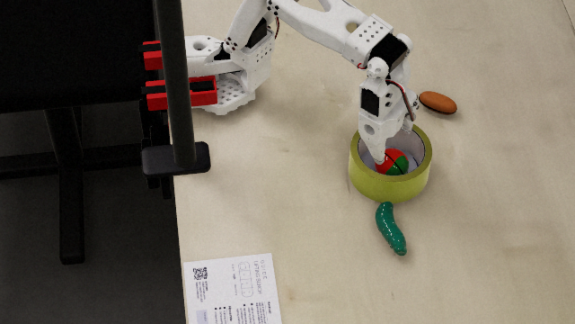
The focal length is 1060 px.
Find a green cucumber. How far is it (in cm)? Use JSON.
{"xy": [385, 210], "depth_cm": 123.9}
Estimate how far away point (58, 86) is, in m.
1.731
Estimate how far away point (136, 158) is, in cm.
220.5
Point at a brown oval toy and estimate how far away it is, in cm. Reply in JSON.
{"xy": [448, 108], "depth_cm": 134.5}
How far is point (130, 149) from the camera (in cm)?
221.7
